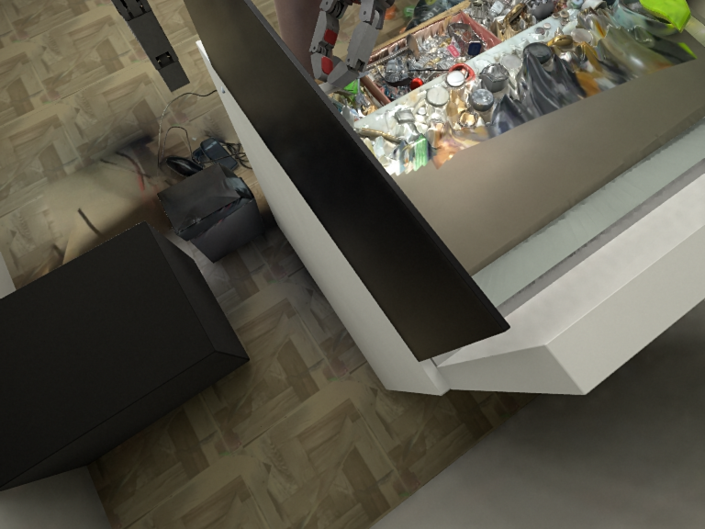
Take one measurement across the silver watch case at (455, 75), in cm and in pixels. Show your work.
True size ≈ 5.5 cm
Endpoints: (447, 82), (469, 66)
Size in the image = √((469 − 447)² + (82 − 66)²) = 27 px
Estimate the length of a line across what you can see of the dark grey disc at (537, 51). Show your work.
True size ≈ 5.2 cm
Endpoints: (524, 47), (551, 56)
Size in the image = √((551 − 524)² + (56 − 47)²) = 28 px
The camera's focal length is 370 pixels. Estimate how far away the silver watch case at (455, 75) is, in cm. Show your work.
Depth = focal length × true size ÷ size in the image = 370 × 5.5 ÷ 27 = 75.4 cm
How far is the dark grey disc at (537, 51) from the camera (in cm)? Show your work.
Depth = focal length × true size ÷ size in the image = 370 × 5.2 ÷ 28 = 68.7 cm
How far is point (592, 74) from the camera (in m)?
0.70
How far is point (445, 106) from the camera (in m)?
0.70
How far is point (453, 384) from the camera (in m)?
0.53
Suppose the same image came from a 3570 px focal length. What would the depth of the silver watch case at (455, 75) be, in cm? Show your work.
Depth = focal length × true size ÷ size in the image = 3570 × 5.5 ÷ 27 = 727.2 cm
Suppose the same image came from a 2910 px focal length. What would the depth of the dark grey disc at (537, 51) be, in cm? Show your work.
Depth = focal length × true size ÷ size in the image = 2910 × 5.2 ÷ 28 = 540.4 cm
